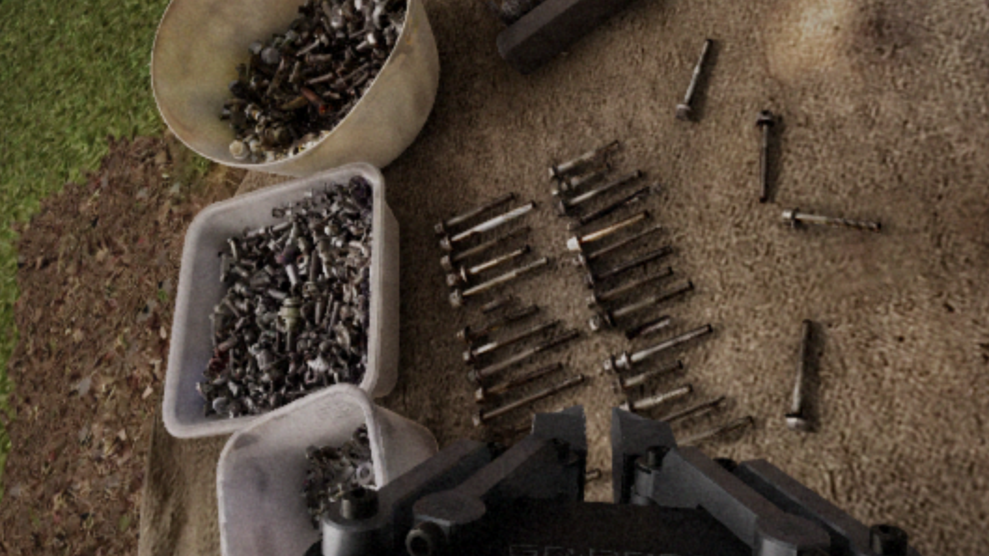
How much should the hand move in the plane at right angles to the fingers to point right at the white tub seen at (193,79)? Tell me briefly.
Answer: Approximately 246 mm to the left and 125 mm up.
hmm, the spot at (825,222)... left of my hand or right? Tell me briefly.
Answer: Looks like right.
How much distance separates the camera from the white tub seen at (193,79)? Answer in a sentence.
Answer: I'd estimate 494 mm.
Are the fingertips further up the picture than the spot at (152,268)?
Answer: No.
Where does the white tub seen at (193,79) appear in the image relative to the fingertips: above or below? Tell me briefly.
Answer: The white tub seen at (193,79) appears above the fingertips in the image.
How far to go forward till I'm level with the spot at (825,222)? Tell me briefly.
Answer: The spot at (825,222): 152 mm.
